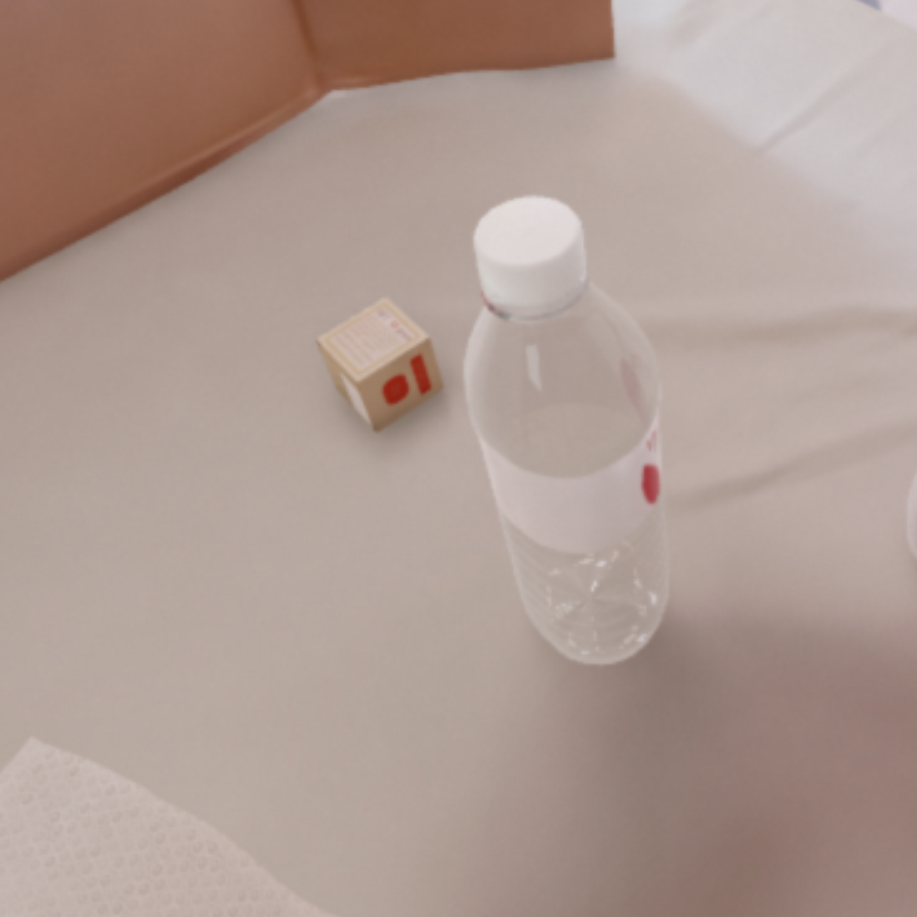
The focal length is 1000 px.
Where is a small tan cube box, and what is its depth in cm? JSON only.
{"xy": [397, 359], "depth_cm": 51.0}
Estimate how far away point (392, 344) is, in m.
0.515
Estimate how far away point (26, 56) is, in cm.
58.3
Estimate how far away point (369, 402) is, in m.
0.514
